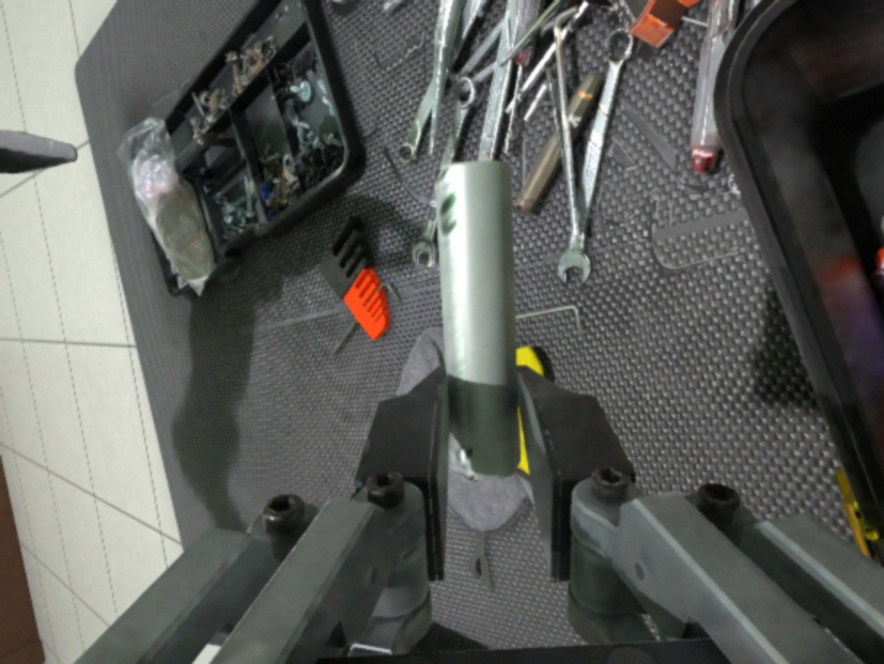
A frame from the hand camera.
sideways offset of the combination wrench at (568,260) from fingertips	Right: 0.060 m.
range to the combination wrench at (568,260)	0.332 m.
